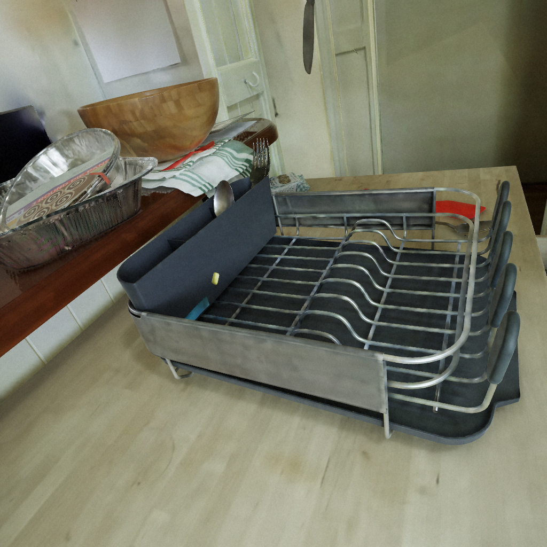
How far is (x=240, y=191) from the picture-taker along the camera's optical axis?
0.603 meters

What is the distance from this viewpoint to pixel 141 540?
319 millimetres

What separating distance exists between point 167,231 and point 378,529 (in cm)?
38.4

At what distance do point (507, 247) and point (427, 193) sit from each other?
0.646ft

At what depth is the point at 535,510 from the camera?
27.7 centimetres

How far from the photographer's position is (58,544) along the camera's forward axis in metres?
0.331

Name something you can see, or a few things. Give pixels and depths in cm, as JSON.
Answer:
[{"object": "silver fork", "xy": [260, 172], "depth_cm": 58.8}, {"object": "table knife", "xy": [307, 64], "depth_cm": 57.7}, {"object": "grey utensil caddy", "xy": [167, 262], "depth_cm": 41.4}, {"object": "silver foil tray", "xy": [18, 251], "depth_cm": 42.9}]

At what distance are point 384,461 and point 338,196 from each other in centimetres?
37.2

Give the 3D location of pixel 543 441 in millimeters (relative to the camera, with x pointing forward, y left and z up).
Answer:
(317, -231, -143)

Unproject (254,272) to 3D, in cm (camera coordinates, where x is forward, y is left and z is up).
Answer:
(58.2, 3.0, 0.2)

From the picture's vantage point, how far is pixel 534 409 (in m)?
0.341

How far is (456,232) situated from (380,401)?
0.428m

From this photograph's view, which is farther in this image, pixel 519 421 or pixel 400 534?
pixel 519 421

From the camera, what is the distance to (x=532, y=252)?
1.754ft

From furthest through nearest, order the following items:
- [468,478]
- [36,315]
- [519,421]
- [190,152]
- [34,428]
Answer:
[190,152]
[34,428]
[36,315]
[519,421]
[468,478]

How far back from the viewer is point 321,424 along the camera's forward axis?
14.79 inches

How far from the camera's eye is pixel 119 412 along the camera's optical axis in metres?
0.444

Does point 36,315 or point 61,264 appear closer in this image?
point 36,315
